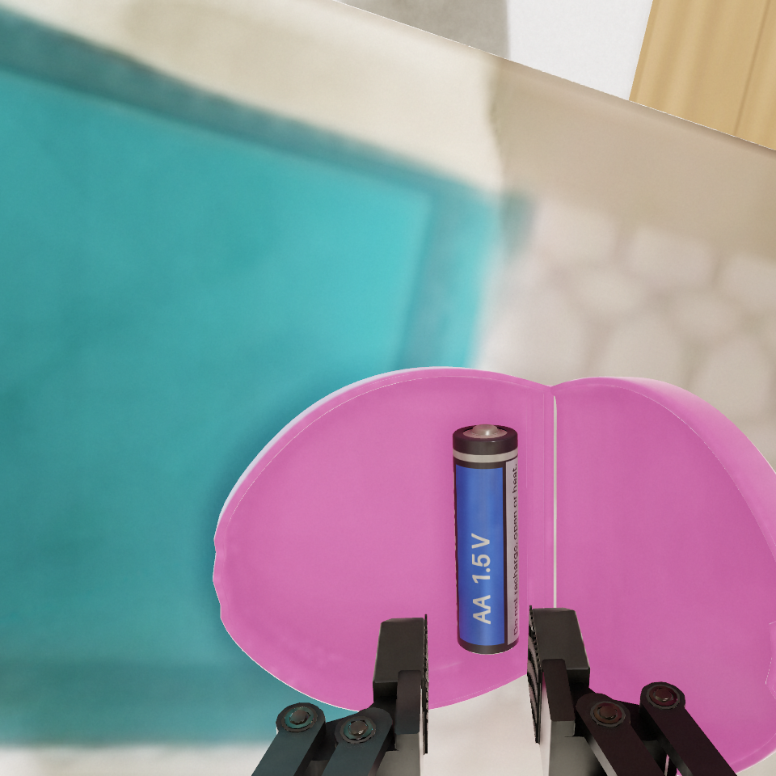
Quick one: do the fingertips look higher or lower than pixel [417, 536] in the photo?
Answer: lower
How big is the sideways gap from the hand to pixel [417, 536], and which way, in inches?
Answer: left: 0.5 inches
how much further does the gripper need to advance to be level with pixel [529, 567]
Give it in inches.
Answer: 0.8 inches
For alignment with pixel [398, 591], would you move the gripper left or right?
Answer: left
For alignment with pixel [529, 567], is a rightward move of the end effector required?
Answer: yes
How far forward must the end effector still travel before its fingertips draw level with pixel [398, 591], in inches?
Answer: 0.7 inches
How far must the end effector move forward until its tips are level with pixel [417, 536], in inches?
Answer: 0.9 inches
